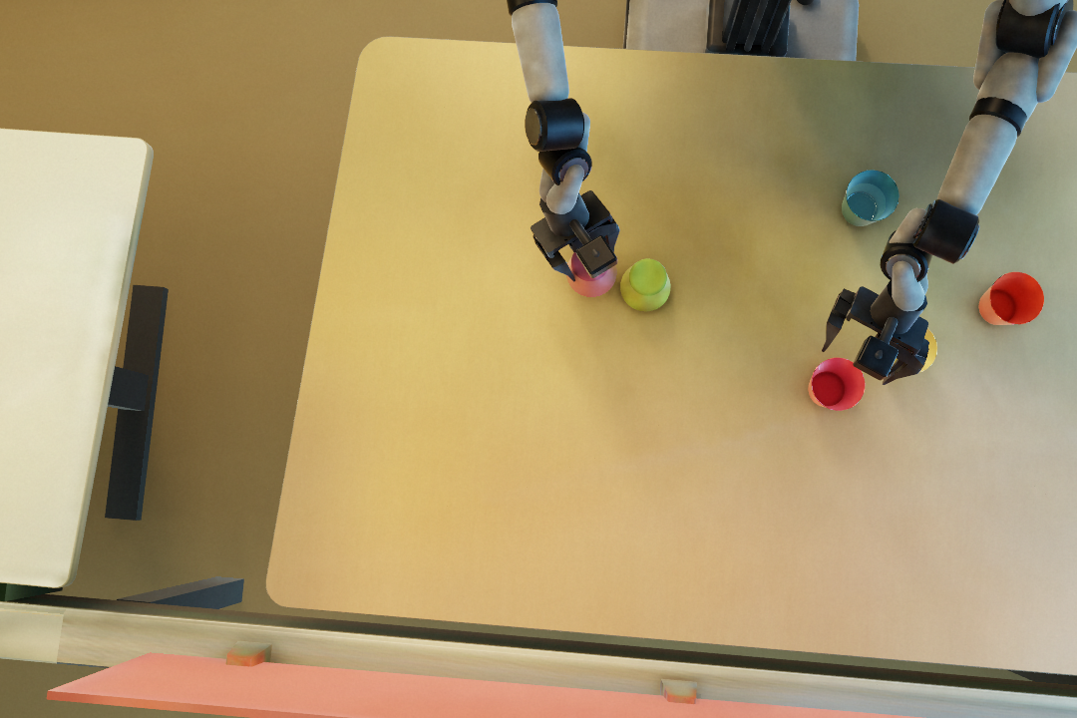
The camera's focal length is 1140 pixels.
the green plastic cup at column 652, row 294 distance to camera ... 5 feet
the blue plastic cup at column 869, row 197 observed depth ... 6 feet
